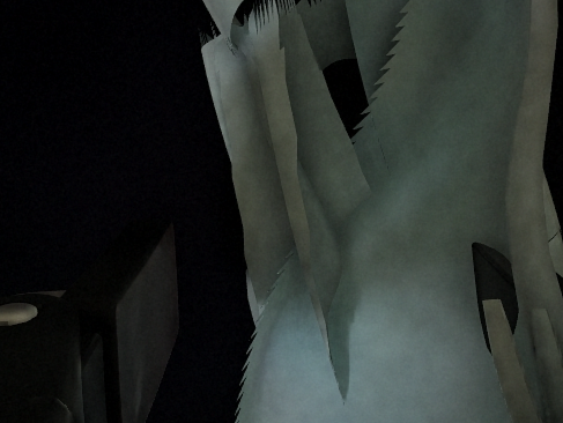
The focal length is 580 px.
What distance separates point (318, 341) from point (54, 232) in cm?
5.8

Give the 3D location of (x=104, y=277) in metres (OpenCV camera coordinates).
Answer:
(-0.022, 0.008, 0.071)

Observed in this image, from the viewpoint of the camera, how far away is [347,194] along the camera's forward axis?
0.096 metres

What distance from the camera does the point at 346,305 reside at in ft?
0.307

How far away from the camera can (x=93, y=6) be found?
4.09 inches

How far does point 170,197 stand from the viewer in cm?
11.3

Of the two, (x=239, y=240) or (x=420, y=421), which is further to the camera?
(x=239, y=240)

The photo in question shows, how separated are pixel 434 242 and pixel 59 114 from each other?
2.78 inches

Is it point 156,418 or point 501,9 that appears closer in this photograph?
point 501,9

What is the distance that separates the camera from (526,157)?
0.205 ft

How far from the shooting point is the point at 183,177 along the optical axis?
113mm

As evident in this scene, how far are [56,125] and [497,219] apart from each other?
0.079 metres

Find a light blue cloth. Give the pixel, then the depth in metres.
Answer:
[343, 380], 0.092 metres

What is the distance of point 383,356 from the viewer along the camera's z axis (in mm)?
90

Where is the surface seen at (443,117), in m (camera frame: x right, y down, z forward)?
(0.027, -0.015, 0.095)

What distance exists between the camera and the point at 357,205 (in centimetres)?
9.7

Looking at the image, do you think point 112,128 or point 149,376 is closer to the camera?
point 149,376
